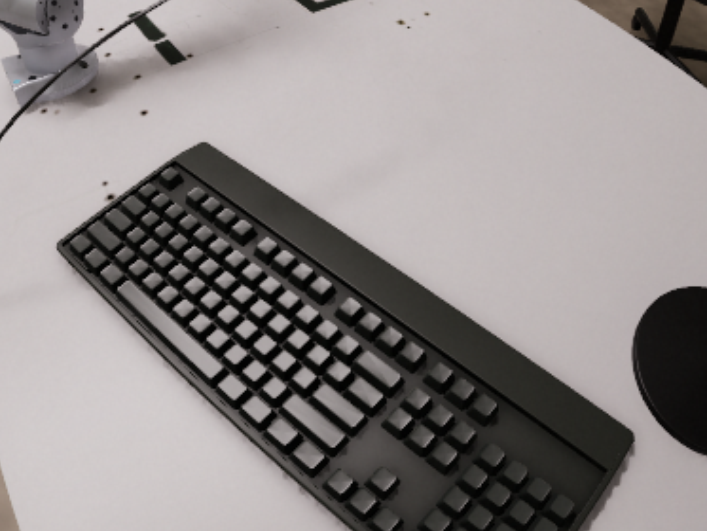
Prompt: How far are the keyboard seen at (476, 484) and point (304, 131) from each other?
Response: Approx. 36.6 centimetres.

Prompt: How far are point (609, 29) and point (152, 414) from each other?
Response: Approx. 69.3 centimetres.

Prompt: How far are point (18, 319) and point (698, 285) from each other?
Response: Approx. 56.6 centimetres.

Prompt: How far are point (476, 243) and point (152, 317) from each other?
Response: Approx. 26.4 centimetres.

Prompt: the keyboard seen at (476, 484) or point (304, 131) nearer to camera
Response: The keyboard seen at (476, 484).

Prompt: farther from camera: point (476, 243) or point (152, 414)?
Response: Point (476, 243).

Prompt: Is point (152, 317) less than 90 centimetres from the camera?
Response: Yep.

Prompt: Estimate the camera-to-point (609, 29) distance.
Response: Approx. 73.7 centimetres.

